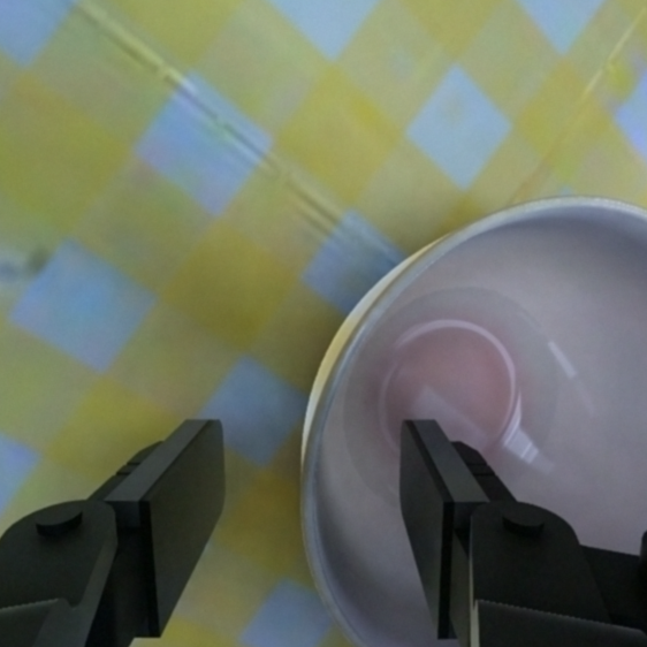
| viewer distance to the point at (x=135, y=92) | 4.7 inches. |
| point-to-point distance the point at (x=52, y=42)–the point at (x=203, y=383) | 3.7 inches. |
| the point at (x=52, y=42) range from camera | 4.5 inches. |
